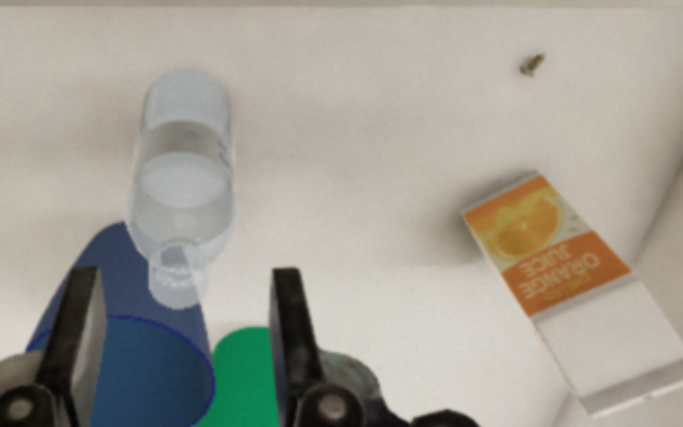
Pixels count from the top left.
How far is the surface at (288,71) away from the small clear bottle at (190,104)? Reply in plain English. I'd say 0.056m.
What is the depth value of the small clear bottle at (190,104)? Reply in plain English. I'd say 0.210m.
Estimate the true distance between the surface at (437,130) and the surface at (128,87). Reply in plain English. Somewhere around 0.138m.
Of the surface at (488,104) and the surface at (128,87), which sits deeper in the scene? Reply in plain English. It would be the surface at (488,104).
